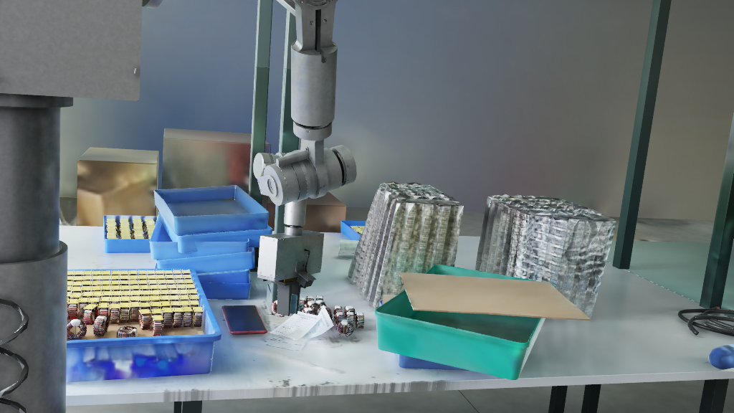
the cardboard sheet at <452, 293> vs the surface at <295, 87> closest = The surface at <295, 87>.
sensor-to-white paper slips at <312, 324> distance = 1.50 metres.
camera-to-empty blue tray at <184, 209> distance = 1.84 metres.
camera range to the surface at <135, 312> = 1.34 metres.
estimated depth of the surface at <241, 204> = 1.92 metres.
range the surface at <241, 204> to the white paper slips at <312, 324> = 0.54 metres.
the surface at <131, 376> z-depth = 1.21 metres.
